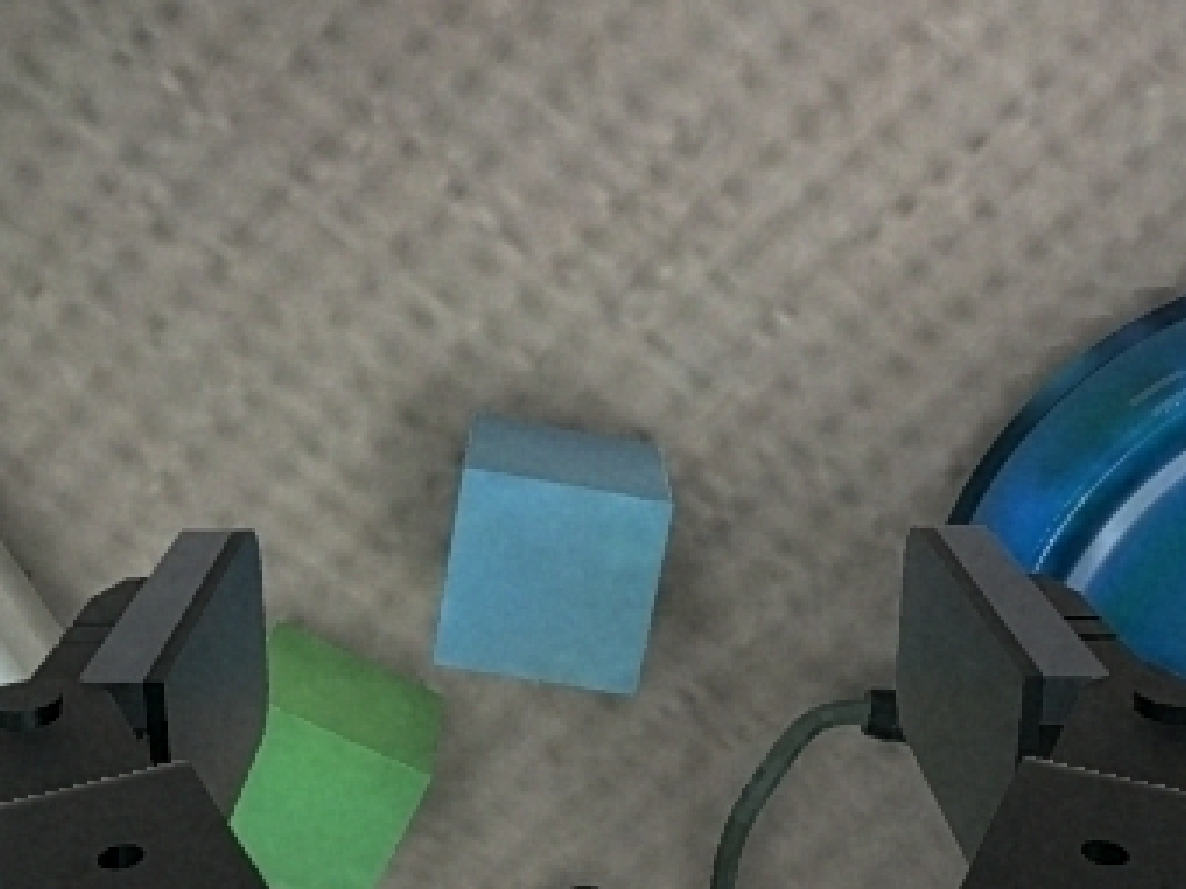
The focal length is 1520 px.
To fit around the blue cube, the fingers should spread 4 centimetres.
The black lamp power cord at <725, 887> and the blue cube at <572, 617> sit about 7 centimetres from each other.
